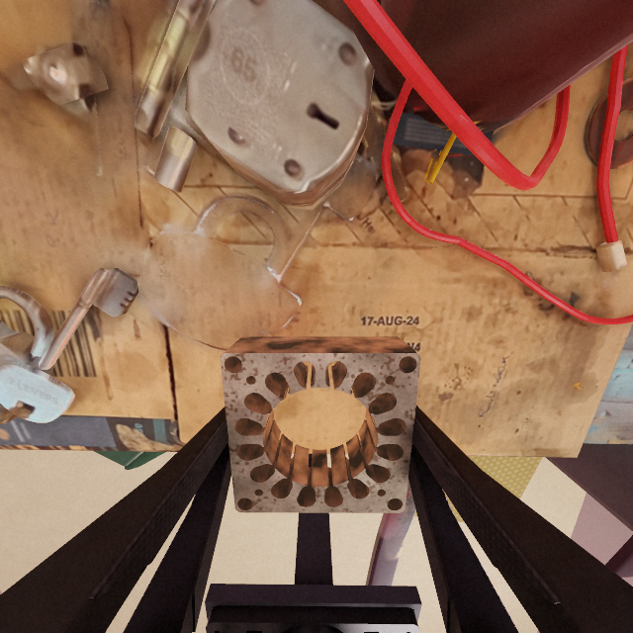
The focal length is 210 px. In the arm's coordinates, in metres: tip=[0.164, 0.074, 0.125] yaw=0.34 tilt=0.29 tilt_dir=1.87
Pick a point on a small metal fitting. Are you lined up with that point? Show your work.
Small metal fitting: pixel (53, 77)
Going straight down, the gripper lands at: (318, 354)
Error right in the picture ≈ -0.130 m
Error up in the picture ≈ 0.152 m
Picture right, in the arm's axes = (cos(yaw), sin(yaw)) = (cos(0.34), sin(0.34)) = (0.943, 0.333)
Picture up, in the arm's axes = (-sin(yaw), cos(yaw)) = (-0.333, 0.943)
Move = error right × picture right + error up × picture up = -0.130 × (0.943, 0.333) + 0.152 × (-0.333, 0.943) = (-0.173, 0.100) m
New position = tip + move = (0.164, 0.074) + (-0.173, 0.100) = (-0.009, 0.174) m
Distance to move = √((-0.173)² + 0.100²) = 0.200 m
Lined up (within 0.02 m)? 0.200 ≥ 0.02, so no
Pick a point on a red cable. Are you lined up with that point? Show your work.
Red cable: pixel (609, 253)
Going straight down, the gripper lands at: (318, 354)
Error right in the picture ≈ 0.181 m
Error up in the picture ≈ 0.071 m
Picture right, in the arm's axes = (cos(yaw), sin(yaw)) = (cos(0.34), sin(0.34)) = (0.943, 0.333)
Picture up, in the arm's axes = (-sin(yaw), cos(yaw)) = (-0.333, 0.943)
Move = error right × picture right + error up × picture up = 0.181 × (0.943, 0.333) + 0.071 × (-0.333, 0.943) = (0.147, 0.127) m
New position = tip + move = (0.164, 0.074) + (0.147, 0.127) = (0.311, 0.201) m
Distance to move = √(0.147² + 0.127²) = 0.194 m
Lined up (within 0.02 m)? 0.194 ≥ 0.02, so no
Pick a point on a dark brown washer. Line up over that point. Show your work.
Dark brown washer: pixel (595, 133)
Going straight down, the gripper lands at: (318, 354)
Error right in the picture ≈ 0.157 m
Error up in the picture ≈ 0.137 m
Picture right, in the arm's axes = (cos(yaw), sin(yaw)) = (cos(0.34), sin(0.34)) = (0.943, 0.333)
Picture up, in the arm's axes = (-sin(yaw), cos(yaw)) = (-0.333, 0.943)
Move = error right × picture right + error up × picture up = 0.157 × (0.943, 0.333) + 0.137 × (-0.333, 0.943) = (0.102, 0.181) m
New position = tip + move = (0.164, 0.074) + (0.102, 0.181) = (0.266, 0.255) m
Distance to move = √(0.102² + 0.181²) = 0.208 m
Already lined up (within 0.02 m)? 0.208 ≥ 0.02, so no
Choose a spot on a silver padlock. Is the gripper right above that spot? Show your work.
Silver padlock: pixel (259, 71)
Going straight down, the gripper lands at: (318, 354)
Error right in the picture ≈ -0.026 m
Error up in the picture ≈ 0.141 m
Picture right, in the arm's axes = (cos(yaw), sin(yaw)) = (cos(0.34), sin(0.34)) = (0.943, 0.333)
Picture up, in the arm's axes = (-sin(yaw), cos(yaw)) = (-0.333, 0.943)
Move = error right × picture right + error up × picture up = -0.026 × (0.943, 0.333) + 0.141 × (-0.333, 0.943) = (-0.071, 0.124) m
New position = tip + move = (0.164, 0.074) + (-0.071, 0.124) = (0.093, 0.198) m
Distance to move = √((-0.071)² + 0.124²) = 0.143 m
Lined up (within 0.02 m)? 0.143 ≥ 0.02, so no
